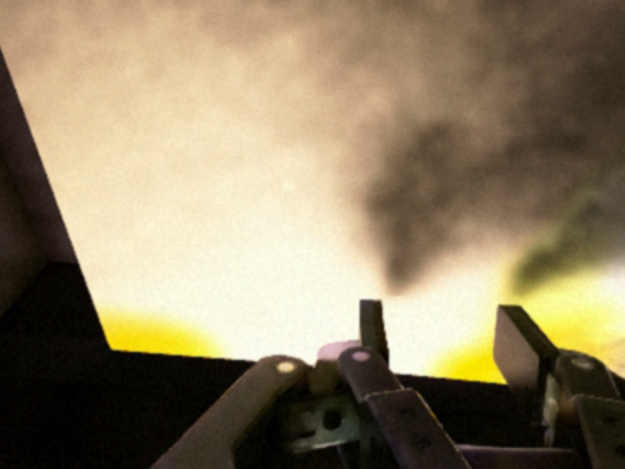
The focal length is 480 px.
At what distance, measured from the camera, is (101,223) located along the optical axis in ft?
0.605

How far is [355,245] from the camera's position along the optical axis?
0.177 meters

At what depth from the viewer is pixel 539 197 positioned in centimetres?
15.7

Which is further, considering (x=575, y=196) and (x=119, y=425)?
(x=119, y=425)

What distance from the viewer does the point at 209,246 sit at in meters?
0.184

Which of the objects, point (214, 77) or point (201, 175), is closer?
point (214, 77)

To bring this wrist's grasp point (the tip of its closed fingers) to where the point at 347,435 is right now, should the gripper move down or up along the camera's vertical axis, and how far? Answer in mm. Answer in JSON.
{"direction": "down", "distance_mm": 18}

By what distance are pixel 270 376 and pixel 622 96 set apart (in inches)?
4.97

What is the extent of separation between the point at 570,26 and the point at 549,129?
0.097 feet

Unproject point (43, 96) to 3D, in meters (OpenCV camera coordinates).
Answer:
(-0.085, -0.044, 0.156)

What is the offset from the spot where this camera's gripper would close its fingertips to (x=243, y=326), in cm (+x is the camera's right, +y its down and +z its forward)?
(-7.4, 0.7, 4.1)

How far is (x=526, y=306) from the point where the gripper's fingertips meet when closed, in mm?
46

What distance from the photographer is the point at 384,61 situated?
136mm

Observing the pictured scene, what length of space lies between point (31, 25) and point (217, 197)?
0.073 metres

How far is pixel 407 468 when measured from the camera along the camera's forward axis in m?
0.079

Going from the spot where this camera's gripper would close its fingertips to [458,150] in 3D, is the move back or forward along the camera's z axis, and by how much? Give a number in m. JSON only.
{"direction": "back", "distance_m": 0.019}

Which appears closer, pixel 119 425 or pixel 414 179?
pixel 414 179

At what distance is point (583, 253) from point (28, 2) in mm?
194

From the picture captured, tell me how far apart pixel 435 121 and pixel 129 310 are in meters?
0.149

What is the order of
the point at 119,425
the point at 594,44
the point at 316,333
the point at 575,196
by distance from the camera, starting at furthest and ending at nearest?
the point at 119,425 > the point at 316,333 > the point at 575,196 > the point at 594,44

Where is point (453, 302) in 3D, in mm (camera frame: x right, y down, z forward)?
(56, 27, 189)

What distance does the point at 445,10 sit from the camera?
0.126 metres

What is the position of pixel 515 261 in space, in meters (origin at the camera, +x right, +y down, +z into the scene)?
(0.075, 0.010, 0.174)

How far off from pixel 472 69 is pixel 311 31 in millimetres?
47

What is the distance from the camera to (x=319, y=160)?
15.7 centimetres

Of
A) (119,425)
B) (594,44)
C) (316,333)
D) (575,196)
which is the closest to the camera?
(594,44)

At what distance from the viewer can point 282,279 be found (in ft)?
0.623
